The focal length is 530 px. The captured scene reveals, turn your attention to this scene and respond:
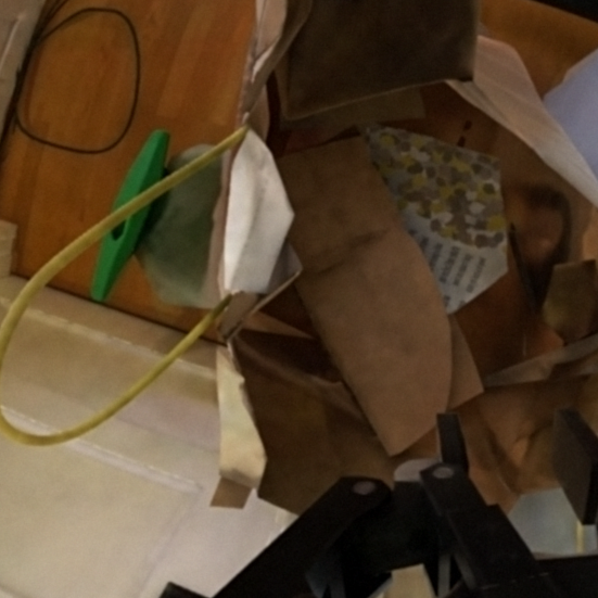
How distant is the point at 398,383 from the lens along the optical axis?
1.050 feet

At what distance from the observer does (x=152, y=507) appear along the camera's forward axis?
58.9cm

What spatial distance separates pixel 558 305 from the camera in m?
0.24

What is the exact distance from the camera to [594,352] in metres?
0.26

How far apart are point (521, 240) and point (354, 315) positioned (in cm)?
18.4

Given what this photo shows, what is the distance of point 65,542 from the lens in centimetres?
49.0

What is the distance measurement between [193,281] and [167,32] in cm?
72.1

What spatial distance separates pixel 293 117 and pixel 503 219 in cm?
14.6

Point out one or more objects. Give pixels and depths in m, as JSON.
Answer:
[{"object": "brown paper bag", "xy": [359, 262], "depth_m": 0.321}]

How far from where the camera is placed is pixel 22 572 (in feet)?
1.41

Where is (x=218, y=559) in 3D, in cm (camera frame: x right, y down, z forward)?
(-9.7, 27.1, 51.9)

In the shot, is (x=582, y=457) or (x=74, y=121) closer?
(x=582, y=457)

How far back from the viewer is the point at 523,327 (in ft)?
1.28

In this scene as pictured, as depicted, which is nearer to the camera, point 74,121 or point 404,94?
point 404,94

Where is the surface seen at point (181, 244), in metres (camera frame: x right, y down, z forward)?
(-0.152, -0.071, 0.675)

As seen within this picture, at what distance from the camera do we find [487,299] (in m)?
0.45

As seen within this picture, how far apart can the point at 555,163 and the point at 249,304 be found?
5.33 inches
